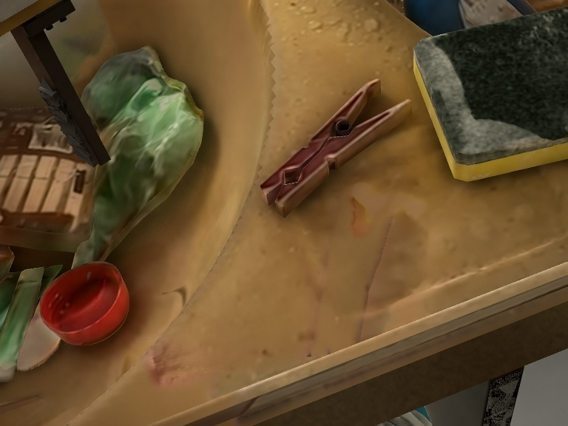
Measure how far the green plastic bag at (140, 170) and the dark red clothespin at (311, 164) are from each other. (in cm) Answer: 18.6 cm
What's the camera depth reading for pixel (95, 97)? (in cm) Answer: 62.1 cm
Need to know how much deeper the green plastic strip at (30, 286) is than the dark red clothespin at (311, 164). (in cm) Answer: 18.1 cm
Measure how far the green plastic strip at (30, 286) and the red bottle cap at (64, 314) are from each other. (in cm) Answer: 2.8 cm
What's the depth to the green plastic bag at (140, 170)? (in cm) Answer: 57.9 cm
I want to know how far the red bottle cap at (64, 314) is from the camera. (in cm) Answer: 59.2 cm
Less than 100 cm between the lens and pixel (129, 268)? (Y/N) Answer: Y
I want the depth gap: how far behind pixel (457, 409) is pixel (179, 171)? (in cm) Answer: 9.2 cm
